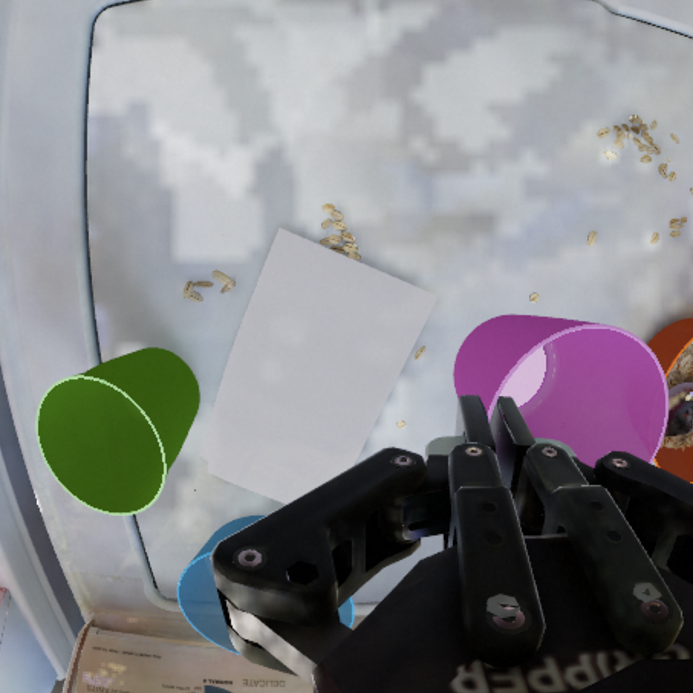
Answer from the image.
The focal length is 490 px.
- Give the depth of the green cup @ [150, 393] relative to the camera.
(A) 12.1 cm (B) 81.4 cm (C) 43.1 cm (D) 22.9 cm
- D
- How far off is the white sheet @ [291, 363] from whoever took this picture?
(A) 6.0 cm (B) 10.2 cm (C) 17.2 cm (D) 29.2 cm
- D
- For this image, determine the depth of the metal spoon @ [686, 398].
(A) 28.8 cm (B) 10.1 cm (C) 17.0 cm (D) 6.0 cm
- A
- The point at [516, 614] nearer to the lens than the point at [505, 190]?
(A) Yes (B) No
- A
- Range to the washer lid @ [479, 98]?
(A) 16.5 cm (B) 25.2 cm (C) 10.8 cm (D) 7.1 cm
- B
- What's the depth to the point at [468, 653]?
(A) 4.3 cm (B) 6.4 cm
- B
- Range to the point at [571, 260]?
(A) 14.3 cm (B) 27.5 cm
- B
- What's the camera's distance to the point at [42, 8]?
(A) 23.2 cm (B) 40.7 cm
- A
